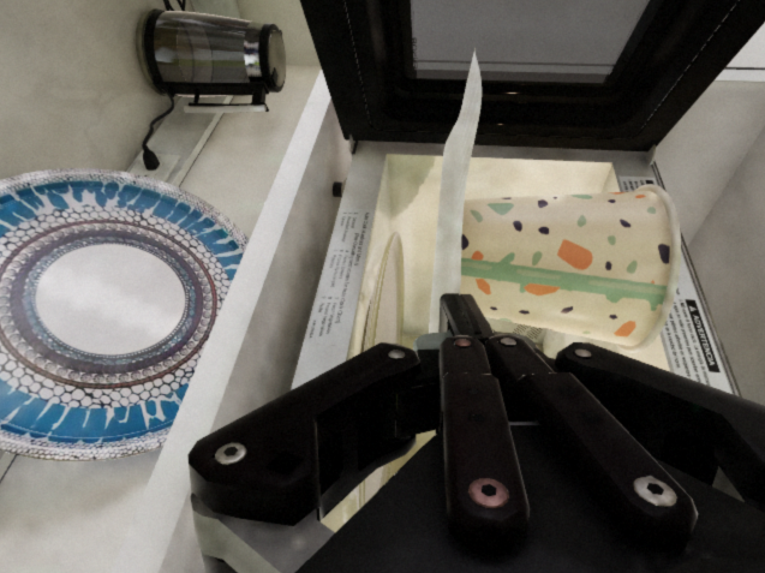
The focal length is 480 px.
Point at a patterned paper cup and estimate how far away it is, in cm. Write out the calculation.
Position in the image: (512, 267)
Edges: (570, 194), (570, 333)
Apparent size = 333 − 194 = 139 px
Physical size ≈ 7.3 cm
Distance from the camera = focal length × physical size / apparent size = 480 × 7.3 / 139 = 25.2 cm
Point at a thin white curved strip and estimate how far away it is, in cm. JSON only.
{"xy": [446, 250], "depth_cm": 19.8}
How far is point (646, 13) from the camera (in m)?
0.293
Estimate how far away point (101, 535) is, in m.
0.539
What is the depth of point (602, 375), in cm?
11.4
